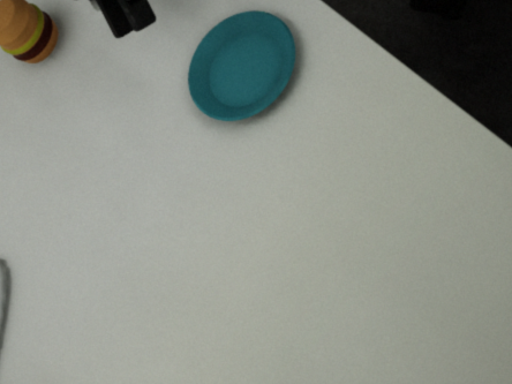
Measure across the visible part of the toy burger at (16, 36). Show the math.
Physical size ≈ 5.2 cm
Opposite edges: (6, 52), (37, 7)
Size in pixels = √((37 - 6)² + (52 - 7)²) = 55 px
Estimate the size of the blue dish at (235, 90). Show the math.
Physical size ≈ 9.6 cm
Opposite edges: (199, 108), (284, 23)
Size in pixels = √((284 - 199)² + (108 - 23)²) = 120 px
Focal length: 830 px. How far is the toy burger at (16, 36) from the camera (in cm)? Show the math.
Depth = focal length × physical size / size in pixels = 830 × 5.2 / 55 = 78.5 cm
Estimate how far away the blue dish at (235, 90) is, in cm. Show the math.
Depth = focal length × physical size / size in pixels = 830 × 9.6 / 120 = 66.4 cm
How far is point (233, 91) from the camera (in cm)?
67.9
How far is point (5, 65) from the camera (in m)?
0.84
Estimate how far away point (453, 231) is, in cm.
55.2
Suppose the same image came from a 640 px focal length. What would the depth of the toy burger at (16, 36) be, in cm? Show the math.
Depth = focal length × physical size / size in pixels = 640 × 5.2 / 55 = 60.5 cm
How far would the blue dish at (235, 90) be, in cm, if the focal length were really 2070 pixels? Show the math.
Depth = focal length × physical size / size in pixels = 2070 × 9.6 / 120 = 165.6 cm
